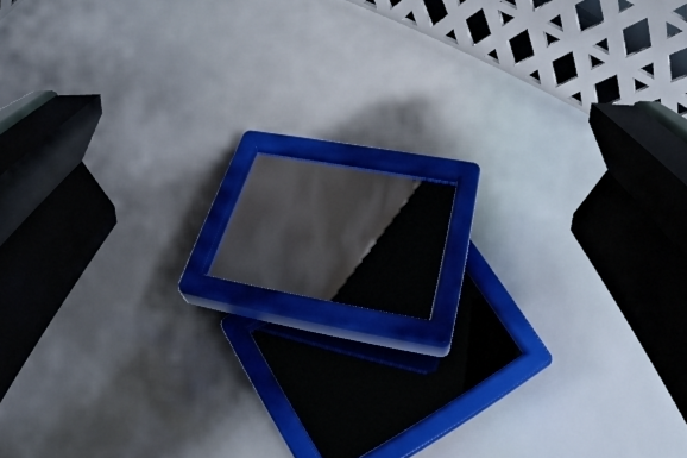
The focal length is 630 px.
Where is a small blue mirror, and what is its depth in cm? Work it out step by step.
Position in the image: (282, 221)
Endpoints: (208, 213), (465, 261)
Apparent span = √((465 - 208)² + (261 - 213)²) = 261 px
Physical span ≈ 5.2 cm
Depth = focal length · physical span / apparent span = 630 · 5.2 / 261 = 12.6 cm
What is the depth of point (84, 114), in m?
0.08
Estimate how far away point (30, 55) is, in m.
0.16
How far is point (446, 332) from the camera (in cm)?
10.7
